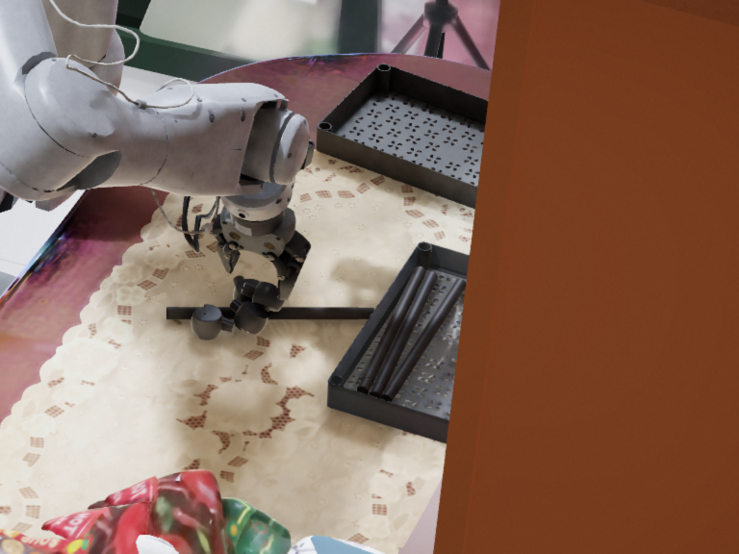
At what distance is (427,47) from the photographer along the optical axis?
456.6cm

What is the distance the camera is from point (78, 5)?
334.8 centimetres

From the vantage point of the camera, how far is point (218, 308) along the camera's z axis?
3455 millimetres

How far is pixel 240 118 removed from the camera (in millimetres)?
3113

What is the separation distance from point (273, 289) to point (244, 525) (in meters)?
0.396

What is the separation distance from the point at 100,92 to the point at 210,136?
16.4 centimetres

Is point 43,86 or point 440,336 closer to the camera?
point 43,86

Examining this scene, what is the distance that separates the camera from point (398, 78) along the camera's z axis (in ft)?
12.568

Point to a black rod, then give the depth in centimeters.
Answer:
(427,334), 344.2 centimeters

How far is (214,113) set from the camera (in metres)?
3.082

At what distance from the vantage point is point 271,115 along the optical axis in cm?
318.3

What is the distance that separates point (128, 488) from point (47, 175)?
0.367 meters

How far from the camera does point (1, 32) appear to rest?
294.0 centimetres

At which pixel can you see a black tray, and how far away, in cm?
(422,176), 367.3 cm

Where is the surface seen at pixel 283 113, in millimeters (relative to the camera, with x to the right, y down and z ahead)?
(-86, -163, 3188)

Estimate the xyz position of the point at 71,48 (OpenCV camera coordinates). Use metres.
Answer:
(-0.317, -0.243, 3.385)

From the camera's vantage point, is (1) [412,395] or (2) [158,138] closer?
(2) [158,138]

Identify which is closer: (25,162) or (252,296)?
(25,162)

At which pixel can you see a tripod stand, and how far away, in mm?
(438, 14), 4557 mm

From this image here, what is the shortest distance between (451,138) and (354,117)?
0.119 m
